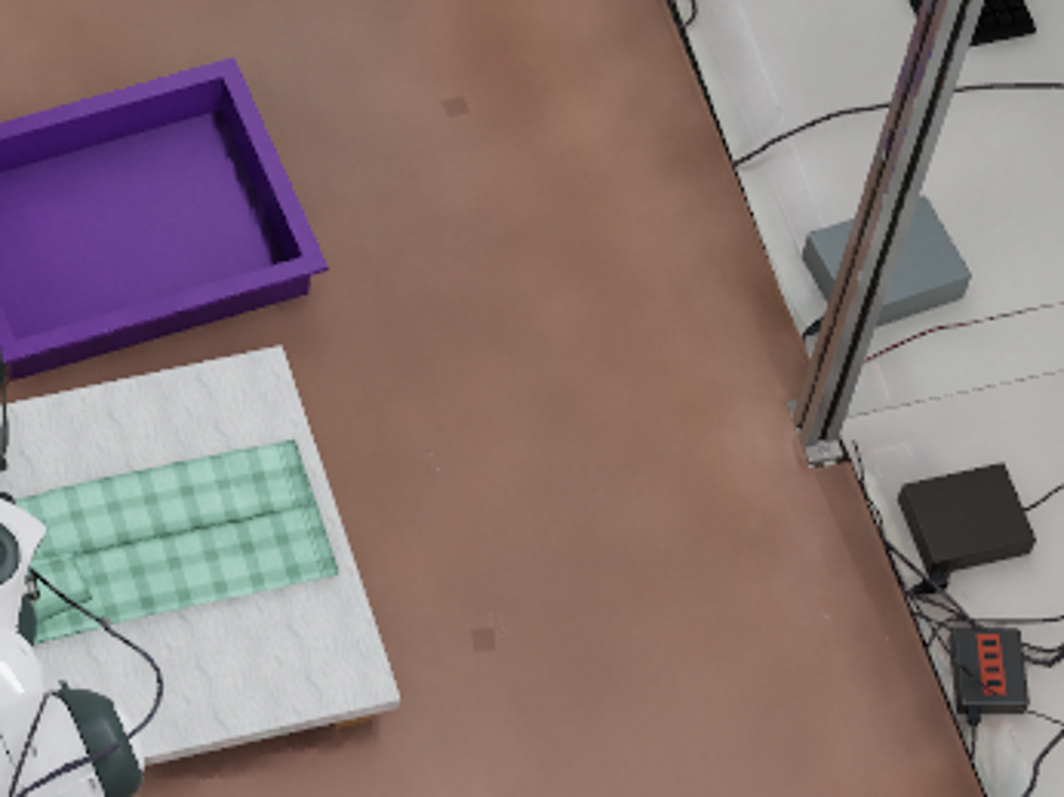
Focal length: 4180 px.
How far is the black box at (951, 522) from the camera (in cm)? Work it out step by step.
Real size: about 12.8 cm
Opposite edges: (910, 532), (1023, 506)
Apparent size = sqrt((1023 - 910)^2 + (532 - 506)^2) = 116 px
Depth = focal length * real size / apparent size = 4180 * 12.8 / 116 = 461.2 cm
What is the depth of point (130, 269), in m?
4.738
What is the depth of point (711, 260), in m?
4.763
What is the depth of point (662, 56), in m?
4.904
